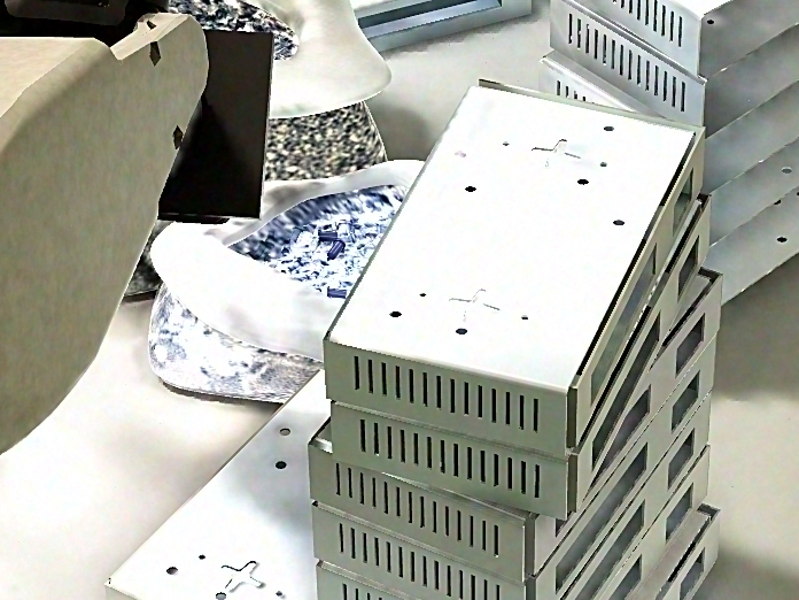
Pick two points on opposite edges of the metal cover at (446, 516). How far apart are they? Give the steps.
Real span ≈ 8.1 cm
Edges: (307, 451), (524, 553)
Span in pixels = √((524 − 307)² + (553 − 451)²) = 240 px
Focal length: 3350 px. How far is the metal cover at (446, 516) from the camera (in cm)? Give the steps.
Distance from the camera = focal length × real span / span in pixels = 3350 × 8.1 / 240 = 113.1 cm
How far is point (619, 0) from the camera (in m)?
1.253
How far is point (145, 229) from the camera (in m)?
1.010
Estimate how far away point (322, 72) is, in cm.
133.3
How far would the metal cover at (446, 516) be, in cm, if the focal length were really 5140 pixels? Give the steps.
Distance from the camera = focal length × real span / span in pixels = 5140 × 8.1 / 240 = 173.5 cm
